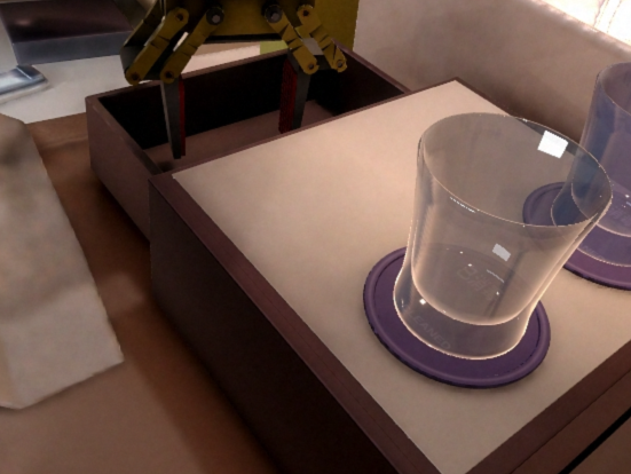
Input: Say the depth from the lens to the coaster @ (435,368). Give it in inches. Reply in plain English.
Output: The camera is 11.1 inches from the coaster @ (435,368).
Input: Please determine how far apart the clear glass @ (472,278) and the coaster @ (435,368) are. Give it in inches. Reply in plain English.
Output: It's about 2.0 inches.
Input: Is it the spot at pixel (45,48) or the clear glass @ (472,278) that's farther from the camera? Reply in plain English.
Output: The spot at pixel (45,48) sits farther back.
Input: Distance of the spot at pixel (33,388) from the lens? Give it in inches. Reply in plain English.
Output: The depth is 14.2 inches.
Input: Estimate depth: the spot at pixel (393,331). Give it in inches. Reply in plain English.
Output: It's about 11.6 inches away.
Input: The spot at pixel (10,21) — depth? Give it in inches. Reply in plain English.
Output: About 79.4 inches from the camera.
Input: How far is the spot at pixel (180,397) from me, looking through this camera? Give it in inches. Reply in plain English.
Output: 14.6 inches from the camera.
